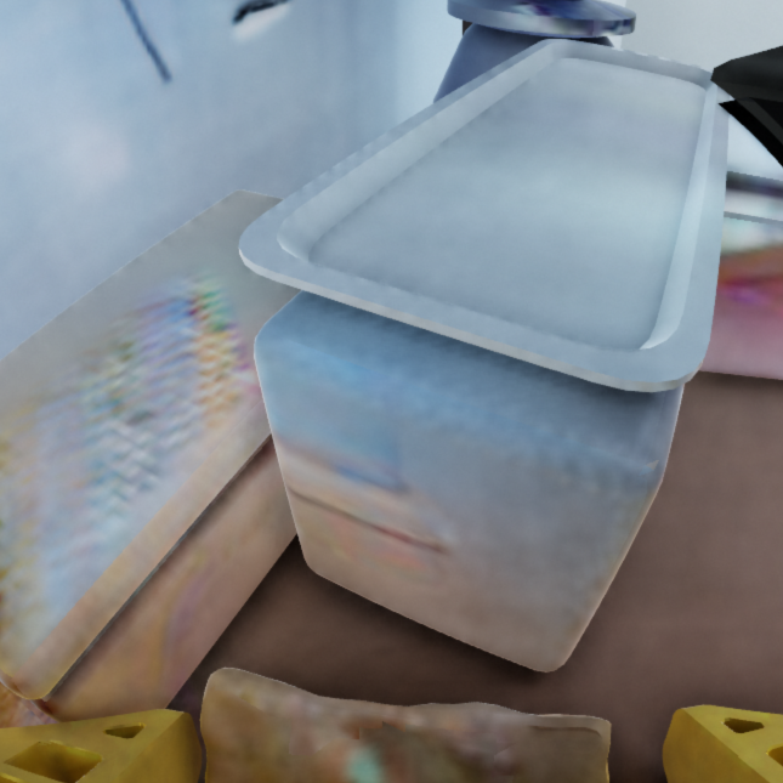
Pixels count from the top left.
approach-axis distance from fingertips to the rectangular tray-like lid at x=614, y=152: 2.5 in.
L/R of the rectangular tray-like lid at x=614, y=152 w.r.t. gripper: Right.
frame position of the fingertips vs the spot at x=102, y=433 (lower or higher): Lower.
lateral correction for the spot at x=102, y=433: Left.
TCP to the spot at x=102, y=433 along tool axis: 0.8 in.
